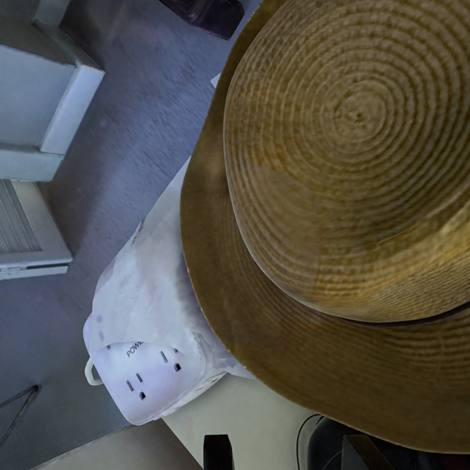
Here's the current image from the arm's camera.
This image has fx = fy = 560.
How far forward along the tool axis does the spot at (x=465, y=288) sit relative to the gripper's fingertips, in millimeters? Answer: 94 millimeters or so.
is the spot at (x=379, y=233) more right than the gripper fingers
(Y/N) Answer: Y
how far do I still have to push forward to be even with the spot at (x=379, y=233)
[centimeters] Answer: About 6.3 centimeters along the axis.
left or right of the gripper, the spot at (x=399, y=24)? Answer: From what I can see, right.
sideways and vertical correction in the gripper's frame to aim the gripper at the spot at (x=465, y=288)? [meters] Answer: Shift 0.097 meters to the right and 0.041 meters up.
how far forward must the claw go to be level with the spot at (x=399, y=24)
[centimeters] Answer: Close to 7.5 centimeters.
